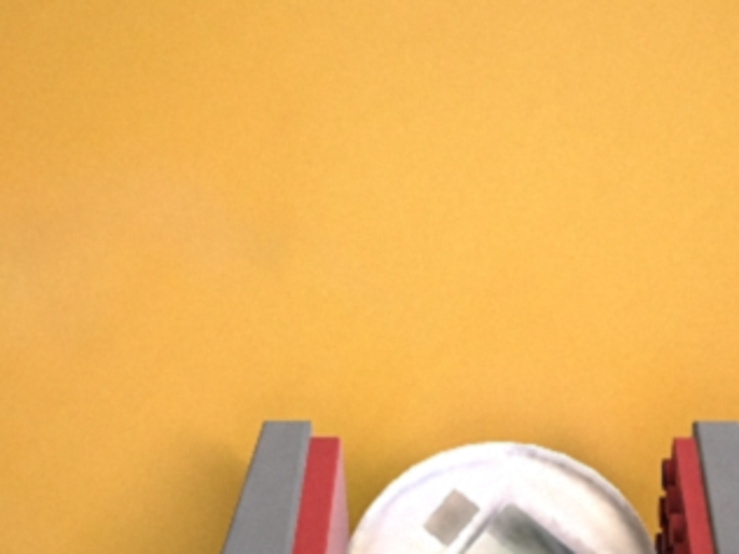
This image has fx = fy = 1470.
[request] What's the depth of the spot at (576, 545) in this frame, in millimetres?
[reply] It's 148 mm away.
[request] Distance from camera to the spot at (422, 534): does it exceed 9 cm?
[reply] Yep.
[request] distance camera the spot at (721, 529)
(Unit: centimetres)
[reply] It's about 13.0 cm away.
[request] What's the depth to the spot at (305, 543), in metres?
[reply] 0.133 m, roughly.
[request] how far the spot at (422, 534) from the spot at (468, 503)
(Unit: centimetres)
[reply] Somewhere around 0.6 cm.
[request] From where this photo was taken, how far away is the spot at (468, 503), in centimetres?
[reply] It's about 14.7 cm away.
